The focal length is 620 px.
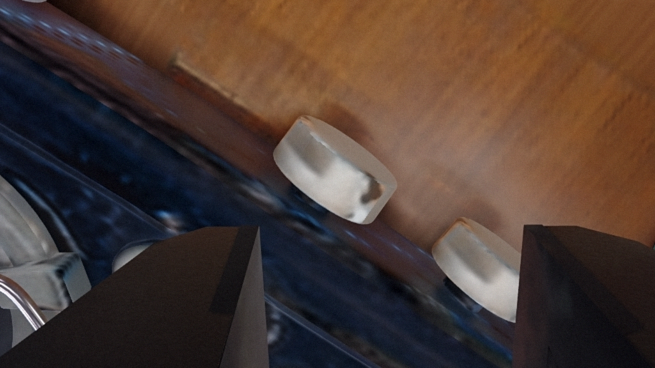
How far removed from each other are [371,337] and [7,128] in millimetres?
91

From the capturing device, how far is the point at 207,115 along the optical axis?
158mm

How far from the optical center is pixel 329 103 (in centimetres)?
17.1

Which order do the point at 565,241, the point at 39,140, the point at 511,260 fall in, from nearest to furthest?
the point at 565,241 → the point at 39,140 → the point at 511,260

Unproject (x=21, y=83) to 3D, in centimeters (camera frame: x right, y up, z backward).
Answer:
(-6.3, 2.1, -12.7)

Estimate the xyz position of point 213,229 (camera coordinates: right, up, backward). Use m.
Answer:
(-0.012, -0.005, -0.065)

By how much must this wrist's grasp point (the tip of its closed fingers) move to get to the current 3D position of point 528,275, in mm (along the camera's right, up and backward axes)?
(14, 6, 9)

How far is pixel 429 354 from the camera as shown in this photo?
0.475ft

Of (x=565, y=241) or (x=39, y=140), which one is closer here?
(x=565, y=241)

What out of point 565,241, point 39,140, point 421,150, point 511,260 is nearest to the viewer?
point 565,241

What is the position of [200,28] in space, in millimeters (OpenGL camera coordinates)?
(-34, 41, -165)

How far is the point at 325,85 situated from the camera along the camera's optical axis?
170mm

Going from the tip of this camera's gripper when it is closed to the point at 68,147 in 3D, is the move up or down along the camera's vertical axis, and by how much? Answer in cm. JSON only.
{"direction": "up", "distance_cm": 2.3}

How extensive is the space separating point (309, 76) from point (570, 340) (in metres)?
0.126

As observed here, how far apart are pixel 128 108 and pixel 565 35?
11.4 centimetres

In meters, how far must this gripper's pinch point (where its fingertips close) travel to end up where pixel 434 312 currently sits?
0.076

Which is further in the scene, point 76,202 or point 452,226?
point 452,226

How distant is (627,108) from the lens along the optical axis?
6.80 inches

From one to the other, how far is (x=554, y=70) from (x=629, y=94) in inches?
0.88

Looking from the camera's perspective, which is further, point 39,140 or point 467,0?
point 467,0

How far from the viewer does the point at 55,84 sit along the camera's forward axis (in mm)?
128

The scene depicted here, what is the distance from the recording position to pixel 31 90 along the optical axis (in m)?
0.127

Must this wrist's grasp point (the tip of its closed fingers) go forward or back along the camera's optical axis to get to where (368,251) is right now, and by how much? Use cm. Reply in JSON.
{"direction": "forward", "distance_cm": 7.6}

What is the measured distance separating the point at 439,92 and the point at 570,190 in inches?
1.92

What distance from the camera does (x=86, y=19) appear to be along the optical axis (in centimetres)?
16.4

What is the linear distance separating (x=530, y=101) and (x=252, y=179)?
83mm

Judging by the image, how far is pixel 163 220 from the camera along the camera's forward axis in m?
0.135
